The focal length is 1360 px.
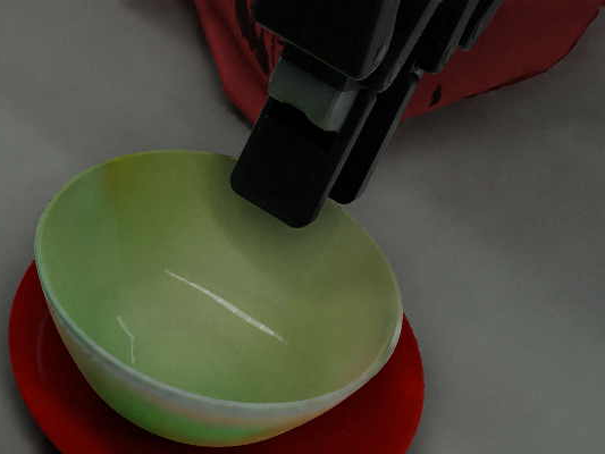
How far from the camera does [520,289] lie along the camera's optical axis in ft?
1.24

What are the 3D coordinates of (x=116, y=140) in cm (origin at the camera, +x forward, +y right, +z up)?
(37.8, -5.2, 2.4)

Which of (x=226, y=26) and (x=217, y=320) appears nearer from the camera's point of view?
(x=217, y=320)

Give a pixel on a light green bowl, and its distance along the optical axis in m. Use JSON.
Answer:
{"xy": [251, 326], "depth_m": 0.332}

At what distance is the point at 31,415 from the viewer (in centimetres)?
30.8

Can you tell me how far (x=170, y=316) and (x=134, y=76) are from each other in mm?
97

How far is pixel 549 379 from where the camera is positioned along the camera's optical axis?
1.167 ft

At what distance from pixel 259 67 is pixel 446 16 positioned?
8.0cm

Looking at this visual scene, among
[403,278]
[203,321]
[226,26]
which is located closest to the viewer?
[203,321]

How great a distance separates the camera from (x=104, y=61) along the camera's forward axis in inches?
15.77

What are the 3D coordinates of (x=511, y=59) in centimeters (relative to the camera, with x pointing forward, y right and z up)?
(41.3, 6.3, 5.1)

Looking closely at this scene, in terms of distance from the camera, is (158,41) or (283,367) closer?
(283,367)

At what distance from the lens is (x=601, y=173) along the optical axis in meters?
0.42

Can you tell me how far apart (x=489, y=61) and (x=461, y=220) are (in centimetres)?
5.2

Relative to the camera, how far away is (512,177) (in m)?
0.41

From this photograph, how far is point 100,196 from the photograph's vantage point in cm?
31.6

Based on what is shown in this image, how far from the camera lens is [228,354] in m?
0.33
